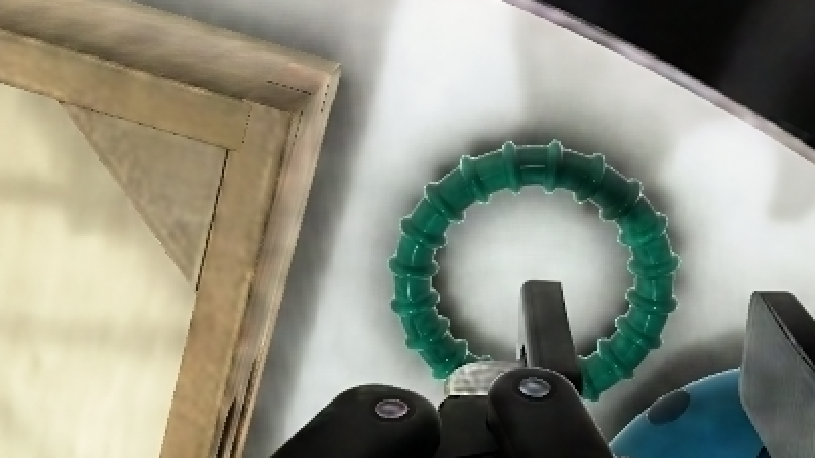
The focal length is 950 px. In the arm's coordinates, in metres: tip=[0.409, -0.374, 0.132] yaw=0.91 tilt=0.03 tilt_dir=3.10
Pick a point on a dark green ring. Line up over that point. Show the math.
Dark green ring: at (610, 188)
Where the gripper would land: (617, 240)
Offset right in the picture ≈ -0.003 m
Offset up in the picture ≈ 0.015 m
Picture right, in the arm's axes = (cos(yaw), sin(yaw)) = (cos(0.91), sin(0.91)) = (0.614, 0.790)
Picture up, in the arm's axes = (-sin(yaw), cos(yaw)) = (-0.790, 0.614)
Move = offset right · picture right + offset up · picture up = -0.003 · (0.614, 0.790) + 0.015 · (-0.790, 0.614) = (-0.014, 0.007) m
Goal = tip + move = (0.409, -0.374) + (-0.014, 0.007) = (0.395, -0.367) m
Length of the move = √((-0.014)² + 0.007²) = 0.016 m
Lined up before the move (within 0.02 m)? 0.016 < 0.02, so yes
